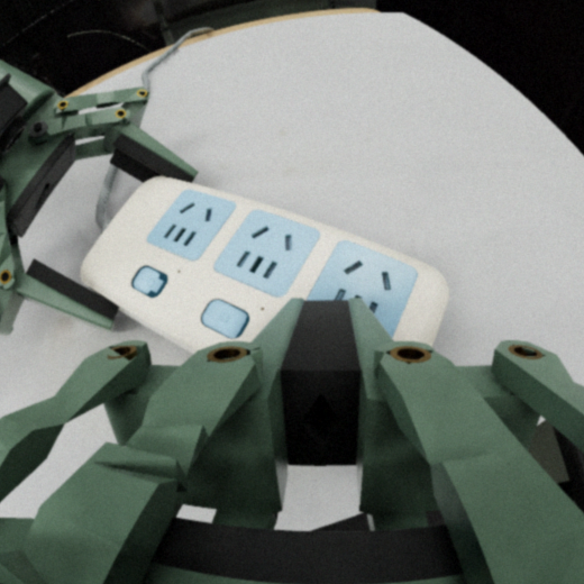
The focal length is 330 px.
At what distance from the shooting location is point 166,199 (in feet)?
0.504

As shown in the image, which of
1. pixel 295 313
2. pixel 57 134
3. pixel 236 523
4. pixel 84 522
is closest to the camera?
pixel 84 522

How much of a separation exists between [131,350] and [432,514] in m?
0.336

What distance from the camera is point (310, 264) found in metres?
0.126

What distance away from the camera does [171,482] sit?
0.90 inches

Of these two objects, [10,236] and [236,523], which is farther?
[10,236]

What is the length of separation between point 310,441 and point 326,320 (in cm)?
3.2

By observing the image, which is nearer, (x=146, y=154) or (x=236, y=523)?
(x=236, y=523)

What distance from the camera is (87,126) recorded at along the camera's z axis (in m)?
0.134

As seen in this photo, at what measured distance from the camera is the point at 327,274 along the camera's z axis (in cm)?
12.3

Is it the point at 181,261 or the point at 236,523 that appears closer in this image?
the point at 236,523

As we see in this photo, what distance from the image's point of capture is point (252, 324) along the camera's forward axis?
0.387 feet

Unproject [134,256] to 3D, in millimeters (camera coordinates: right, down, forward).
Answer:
(-73, -18, 140)

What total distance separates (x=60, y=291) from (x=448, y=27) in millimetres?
1419

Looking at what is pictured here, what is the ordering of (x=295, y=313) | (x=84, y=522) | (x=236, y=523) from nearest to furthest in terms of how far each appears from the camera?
(x=84, y=522), (x=236, y=523), (x=295, y=313)

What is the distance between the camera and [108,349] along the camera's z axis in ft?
0.164

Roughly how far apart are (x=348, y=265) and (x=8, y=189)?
0.538ft

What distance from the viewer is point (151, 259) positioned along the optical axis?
0.452 feet

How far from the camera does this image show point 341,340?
6.6cm

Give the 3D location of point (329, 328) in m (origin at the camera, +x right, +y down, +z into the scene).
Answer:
(0.009, 0.008, 0.074)

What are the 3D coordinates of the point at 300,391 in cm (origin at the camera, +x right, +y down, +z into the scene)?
(0.1, 1.7, 5.4)

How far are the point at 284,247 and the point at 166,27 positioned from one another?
1699mm
